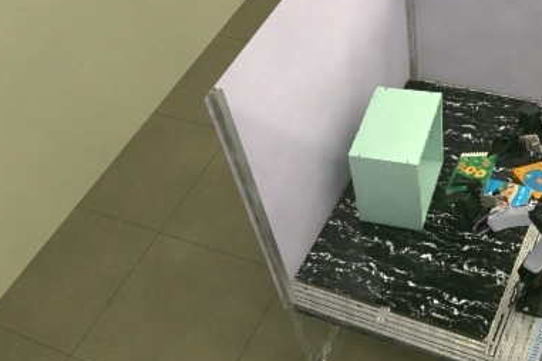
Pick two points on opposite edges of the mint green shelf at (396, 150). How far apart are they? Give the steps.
Physical span ≈ 48.5 cm
Edge pixels: (389, 224), (402, 89)
Span in the image = sqrt((402 - 389)^2 + (224 - 89)^2) = 136 px
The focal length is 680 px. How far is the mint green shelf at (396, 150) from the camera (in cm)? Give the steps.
Distance = focal length * physical span / span in the image = 680 * 48.5 / 136 = 242.5 cm
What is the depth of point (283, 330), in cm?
322.4
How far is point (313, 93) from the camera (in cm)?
222.2
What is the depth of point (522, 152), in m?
2.38
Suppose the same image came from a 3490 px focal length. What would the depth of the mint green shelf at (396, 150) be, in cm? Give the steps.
Distance = focal length * physical span / span in the image = 3490 * 48.5 / 136 = 1244.6 cm
